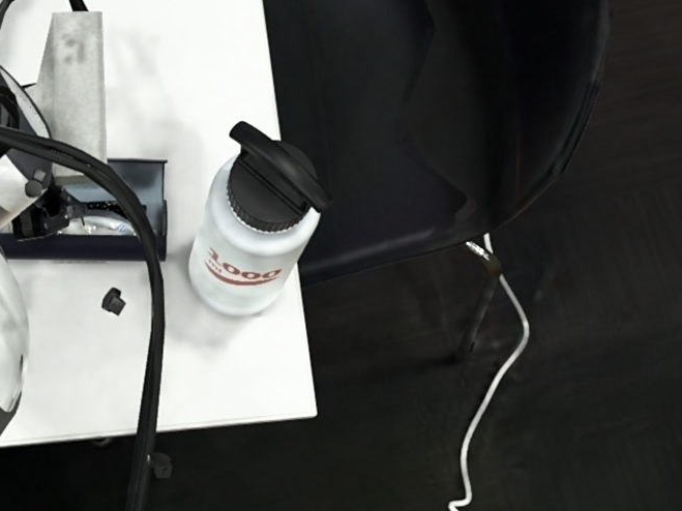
Would you say the spot at (534, 438) sits under 1m away from the camera?
Answer:
Nope
Distance of the white water bottle @ (231, 270) from the lens? Answer in a sentence.
Answer:
The camera sees the white water bottle @ (231, 270) at a depth of 1.16m.
Find the distance between the spot at (95, 265) and the camera. Answer in a sentence.
Answer:
Along the camera's viewing axis, the spot at (95, 265) is 1.27m out.
